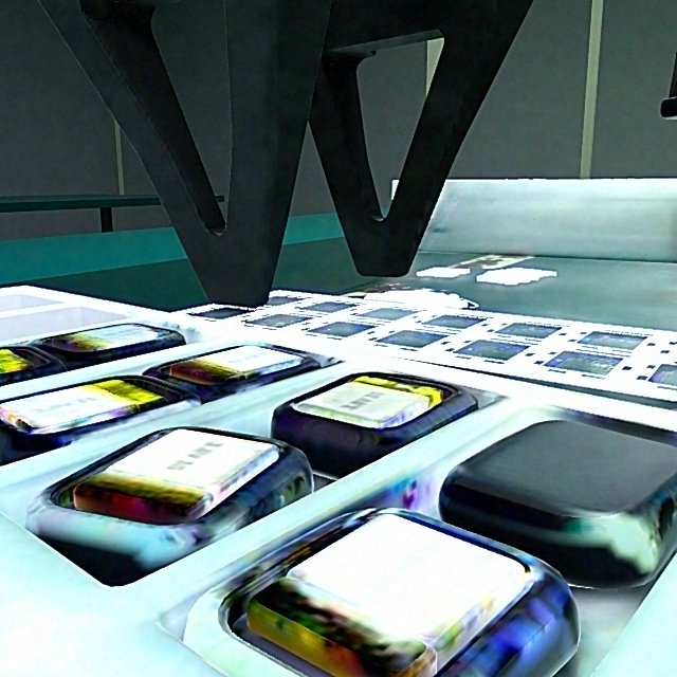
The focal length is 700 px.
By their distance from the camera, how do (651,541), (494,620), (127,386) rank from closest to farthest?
(494,620), (651,541), (127,386)

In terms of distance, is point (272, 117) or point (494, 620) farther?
point (272, 117)

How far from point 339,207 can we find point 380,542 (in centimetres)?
10.6

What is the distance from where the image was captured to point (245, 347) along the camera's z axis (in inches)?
9.08

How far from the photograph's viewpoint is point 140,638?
0.087m

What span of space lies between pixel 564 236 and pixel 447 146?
546 mm

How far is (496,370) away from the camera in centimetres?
27.3

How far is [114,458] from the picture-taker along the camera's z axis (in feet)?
0.466

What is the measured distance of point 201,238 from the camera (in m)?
0.140

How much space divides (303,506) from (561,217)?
24.15 inches

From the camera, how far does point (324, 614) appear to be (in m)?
0.089

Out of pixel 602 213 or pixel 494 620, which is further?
pixel 602 213

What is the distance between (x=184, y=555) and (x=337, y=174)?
0.371ft

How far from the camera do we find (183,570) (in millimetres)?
103

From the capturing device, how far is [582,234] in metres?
0.670

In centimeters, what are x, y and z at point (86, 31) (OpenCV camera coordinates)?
(-4.7, -5.8, 13.2)

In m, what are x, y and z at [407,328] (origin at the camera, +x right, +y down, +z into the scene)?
(0.034, -0.005, 0.351)
